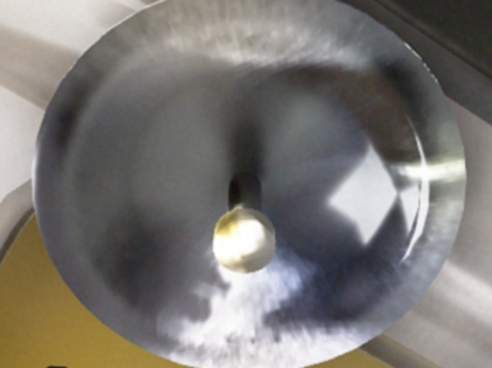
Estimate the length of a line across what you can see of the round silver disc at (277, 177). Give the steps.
Physical span ≈ 7.5 cm
Opposite edges: (32, 177), (466, 177)
Span in pixels = 466 - 32 = 434 px
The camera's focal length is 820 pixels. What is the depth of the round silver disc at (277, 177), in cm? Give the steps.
Depth = focal length × physical span / span in pixels = 820 × 7.5 / 434 = 14.2 cm
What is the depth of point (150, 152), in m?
0.149
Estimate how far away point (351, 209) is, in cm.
15.2
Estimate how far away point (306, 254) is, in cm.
15.7
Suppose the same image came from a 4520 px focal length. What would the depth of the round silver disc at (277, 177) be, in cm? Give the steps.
Depth = focal length × physical span / span in pixels = 4520 × 7.5 / 434 = 78.1 cm
